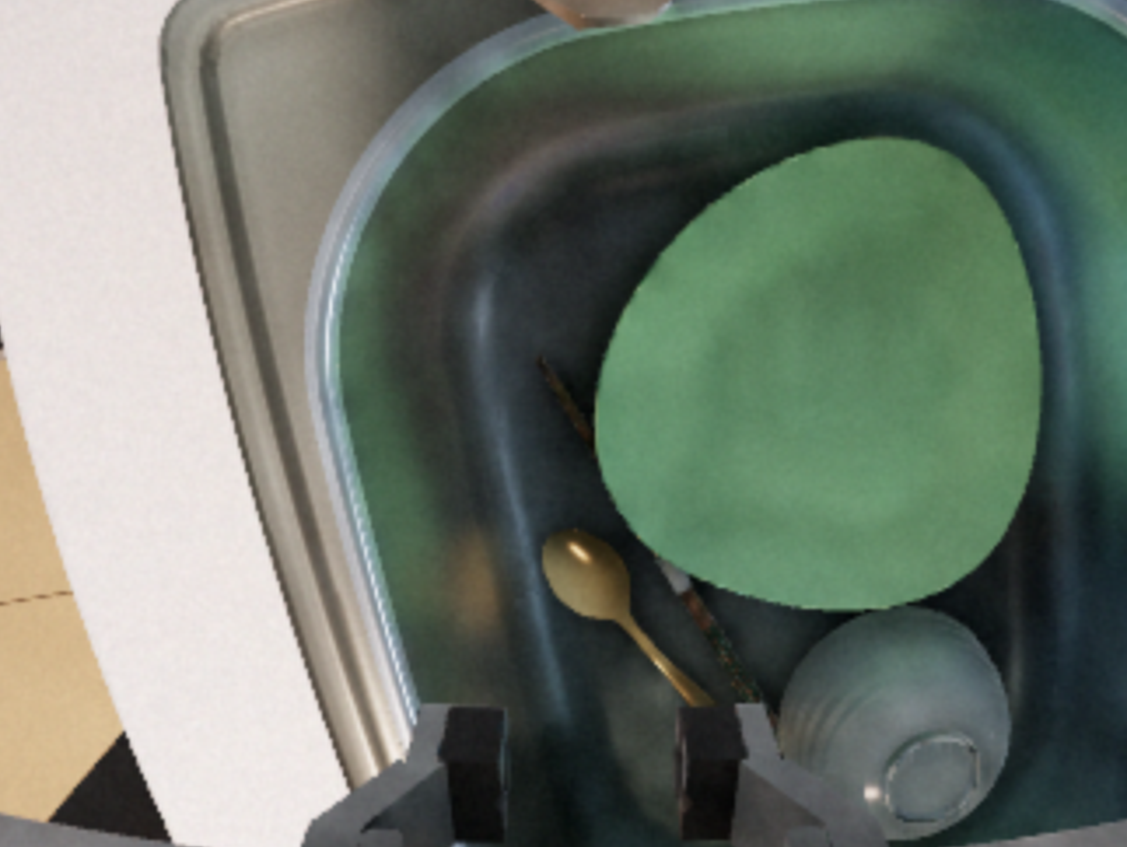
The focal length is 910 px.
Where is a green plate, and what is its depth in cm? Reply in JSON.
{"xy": [803, 299], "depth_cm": 42.8}
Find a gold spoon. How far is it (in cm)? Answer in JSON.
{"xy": [586, 579], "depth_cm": 46.9}
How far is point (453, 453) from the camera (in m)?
0.404
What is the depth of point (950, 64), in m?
0.340
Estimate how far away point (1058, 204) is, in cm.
38.6
